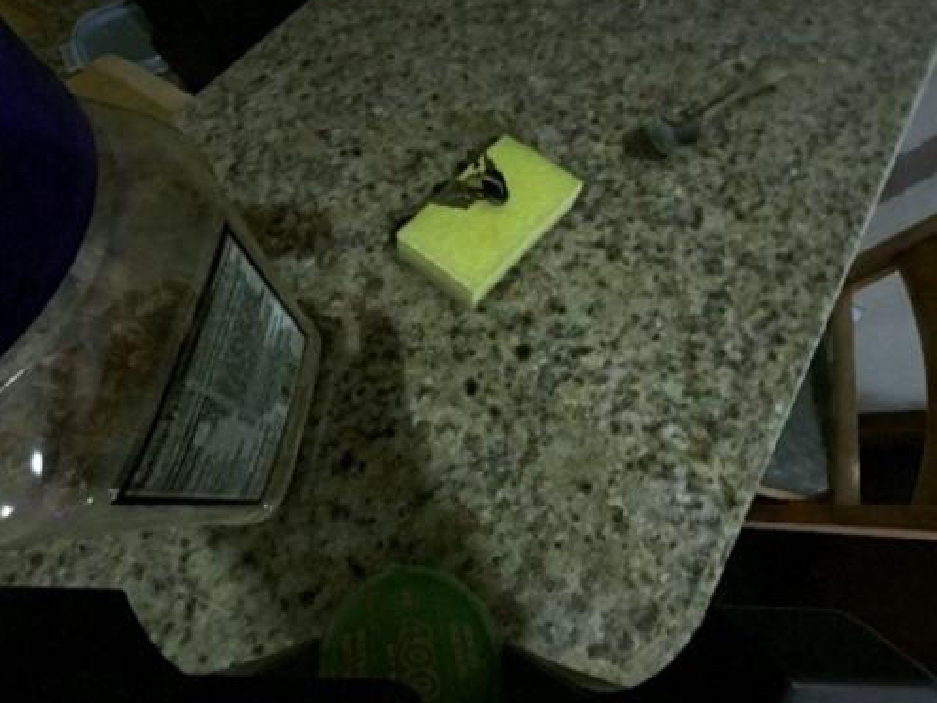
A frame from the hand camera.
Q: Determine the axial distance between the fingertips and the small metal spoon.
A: Approx. 201 millimetres.
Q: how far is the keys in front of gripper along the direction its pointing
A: 159 millimetres along the approach axis.
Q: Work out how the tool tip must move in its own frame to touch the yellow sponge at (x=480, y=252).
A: 43 millimetres right, 158 millimetres up and 138 millimetres forward, gripper frame.
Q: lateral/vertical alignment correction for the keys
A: Go 50 millimetres right and 201 millimetres up.
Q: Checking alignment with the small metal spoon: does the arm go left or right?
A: Right, that's it.
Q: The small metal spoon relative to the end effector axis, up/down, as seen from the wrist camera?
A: Estimate: 248 millimetres up.
